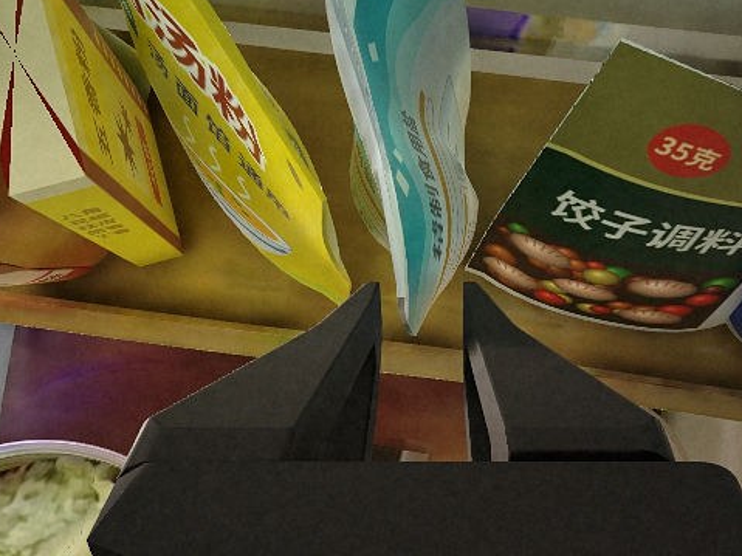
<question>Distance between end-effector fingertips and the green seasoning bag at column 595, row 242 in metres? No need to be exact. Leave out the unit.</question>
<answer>0.10</answer>
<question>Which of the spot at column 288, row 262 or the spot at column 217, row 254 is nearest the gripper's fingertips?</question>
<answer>spot at column 288, row 262</answer>
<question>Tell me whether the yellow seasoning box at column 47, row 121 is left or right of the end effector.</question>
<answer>left</answer>
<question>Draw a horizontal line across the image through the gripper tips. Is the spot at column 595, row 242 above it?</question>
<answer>yes</answer>
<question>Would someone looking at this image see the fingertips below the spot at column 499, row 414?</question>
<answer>no</answer>
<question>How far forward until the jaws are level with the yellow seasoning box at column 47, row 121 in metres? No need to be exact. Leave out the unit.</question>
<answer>0.03</answer>
